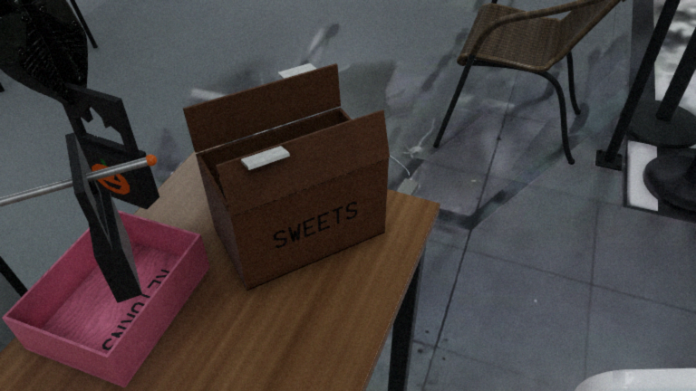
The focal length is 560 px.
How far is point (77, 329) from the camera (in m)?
0.57
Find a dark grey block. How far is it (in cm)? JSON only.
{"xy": [96, 212], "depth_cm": 35.8}
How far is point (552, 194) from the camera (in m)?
2.02
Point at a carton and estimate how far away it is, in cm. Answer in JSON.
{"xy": [333, 186], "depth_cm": 57.7}
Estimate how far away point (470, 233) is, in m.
1.88
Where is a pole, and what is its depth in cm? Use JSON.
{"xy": [30, 194], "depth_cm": 35.6}
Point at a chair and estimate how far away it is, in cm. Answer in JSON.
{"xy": [497, 33], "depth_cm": 207.9}
